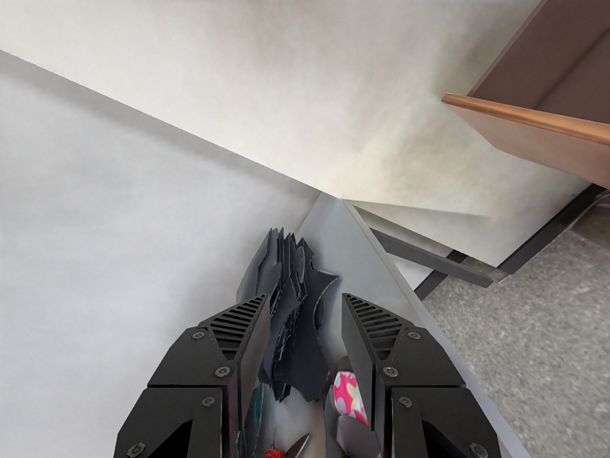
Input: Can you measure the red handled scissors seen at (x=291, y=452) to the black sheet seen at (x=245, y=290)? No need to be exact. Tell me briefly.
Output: I'd say 11 inches.
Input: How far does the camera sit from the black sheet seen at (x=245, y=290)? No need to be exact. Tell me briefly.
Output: It's about 19 inches away.
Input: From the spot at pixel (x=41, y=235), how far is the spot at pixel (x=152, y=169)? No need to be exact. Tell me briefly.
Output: 13 inches
